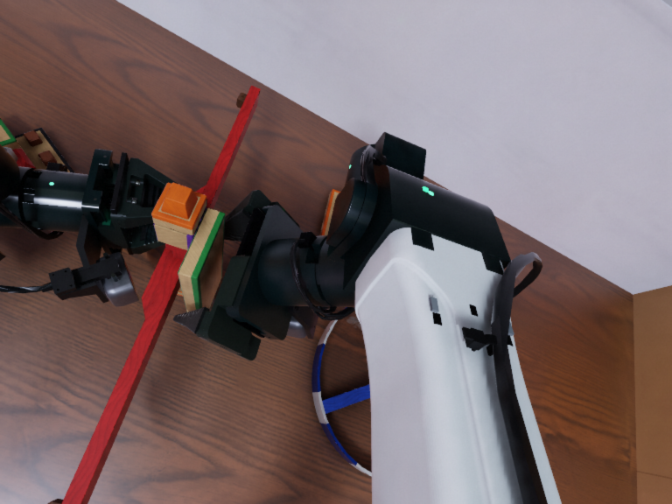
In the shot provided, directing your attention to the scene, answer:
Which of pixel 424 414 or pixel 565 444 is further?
pixel 565 444

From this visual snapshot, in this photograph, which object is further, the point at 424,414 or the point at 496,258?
the point at 496,258

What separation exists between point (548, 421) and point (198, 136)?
702 mm

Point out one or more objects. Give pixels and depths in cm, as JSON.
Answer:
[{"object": "plank", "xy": [154, 297], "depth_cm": 33.8}, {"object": "flywheel", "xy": [337, 400], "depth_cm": 47.3}, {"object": "orange wooden block", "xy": [184, 210], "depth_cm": 28.2}]

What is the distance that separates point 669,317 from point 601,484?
1.070 ft

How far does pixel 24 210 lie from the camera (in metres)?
0.331

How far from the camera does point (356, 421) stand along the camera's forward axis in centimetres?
49.8

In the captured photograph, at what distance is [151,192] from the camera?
1.211 feet

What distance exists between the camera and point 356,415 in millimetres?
500

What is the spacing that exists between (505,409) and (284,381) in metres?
0.408

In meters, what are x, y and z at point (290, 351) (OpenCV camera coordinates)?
(-0.061, 0.132, 0.500)

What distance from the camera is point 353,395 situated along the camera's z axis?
48.2 cm

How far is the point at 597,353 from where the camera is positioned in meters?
0.683

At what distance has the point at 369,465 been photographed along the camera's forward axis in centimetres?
48.4

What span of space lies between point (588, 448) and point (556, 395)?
0.303ft

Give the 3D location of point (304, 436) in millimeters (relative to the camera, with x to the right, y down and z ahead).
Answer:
(-40, 230, 470)

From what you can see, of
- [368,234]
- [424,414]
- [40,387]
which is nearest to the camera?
[424,414]

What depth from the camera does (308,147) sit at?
24.60 inches
